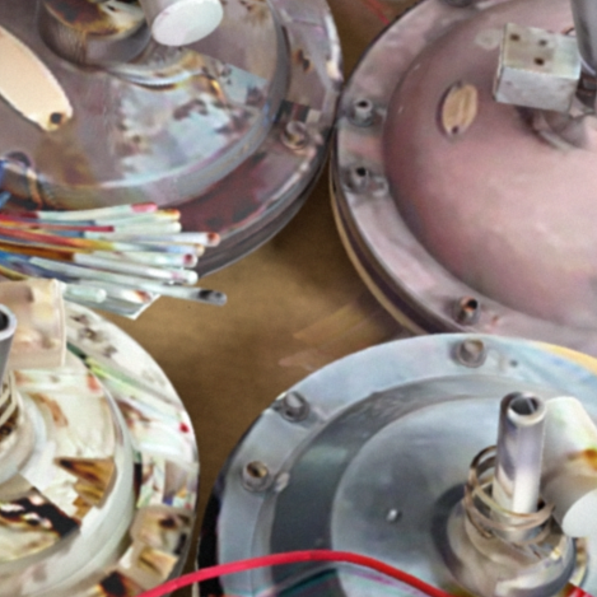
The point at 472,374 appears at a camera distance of 111.3 cm.
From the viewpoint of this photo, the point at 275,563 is 103.8 cm away.
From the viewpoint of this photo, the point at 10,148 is 114.7 cm away.
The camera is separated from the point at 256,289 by 119.0 cm.
